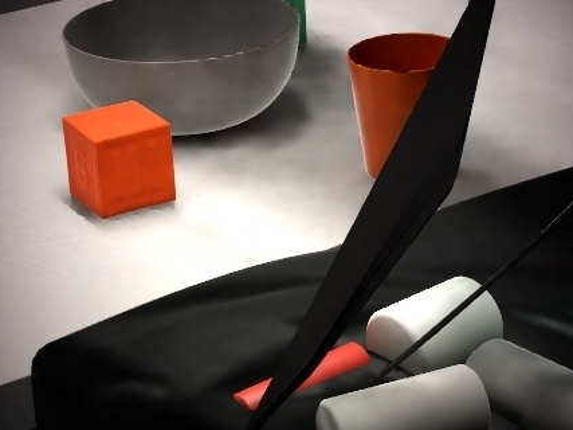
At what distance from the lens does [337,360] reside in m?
0.898

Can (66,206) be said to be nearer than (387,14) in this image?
Yes

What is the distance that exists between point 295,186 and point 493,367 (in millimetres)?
433

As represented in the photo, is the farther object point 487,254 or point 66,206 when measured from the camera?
point 66,206

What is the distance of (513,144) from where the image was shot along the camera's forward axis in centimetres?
132.3

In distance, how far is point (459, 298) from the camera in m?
0.909

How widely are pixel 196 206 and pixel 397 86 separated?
154 millimetres

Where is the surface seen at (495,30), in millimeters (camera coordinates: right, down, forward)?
(170, -150, 1551)

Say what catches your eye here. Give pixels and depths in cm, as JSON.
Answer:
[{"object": "orange-red cube", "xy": [99, 152], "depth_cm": 121.9}]

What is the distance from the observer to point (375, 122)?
4.088 feet

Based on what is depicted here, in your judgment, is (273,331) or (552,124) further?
(552,124)

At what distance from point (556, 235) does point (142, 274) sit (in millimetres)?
257

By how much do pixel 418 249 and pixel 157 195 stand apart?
0.841ft

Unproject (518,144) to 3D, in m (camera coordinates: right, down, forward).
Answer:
(0.161, -0.049, 1.322)

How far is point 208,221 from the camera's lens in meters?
1.230

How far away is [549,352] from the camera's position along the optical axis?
919mm

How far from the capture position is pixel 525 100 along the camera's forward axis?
140.1 cm

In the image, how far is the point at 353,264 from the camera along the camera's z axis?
812 millimetres
